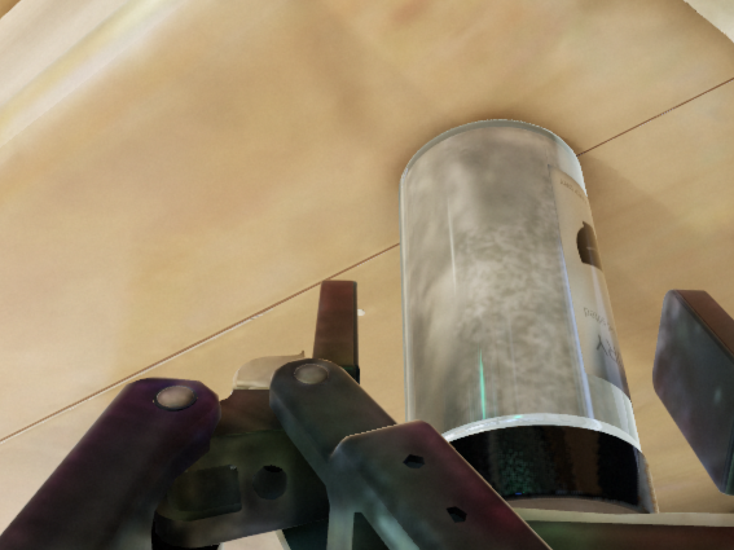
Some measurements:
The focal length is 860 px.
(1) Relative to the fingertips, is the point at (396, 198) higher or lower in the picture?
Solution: Higher
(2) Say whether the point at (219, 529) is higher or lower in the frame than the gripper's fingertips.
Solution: Lower
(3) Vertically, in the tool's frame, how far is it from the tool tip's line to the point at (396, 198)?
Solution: Up: 1.1cm
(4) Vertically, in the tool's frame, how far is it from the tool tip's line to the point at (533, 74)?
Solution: Up: 4.3cm
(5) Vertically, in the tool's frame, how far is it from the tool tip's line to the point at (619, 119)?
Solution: Up: 3.3cm
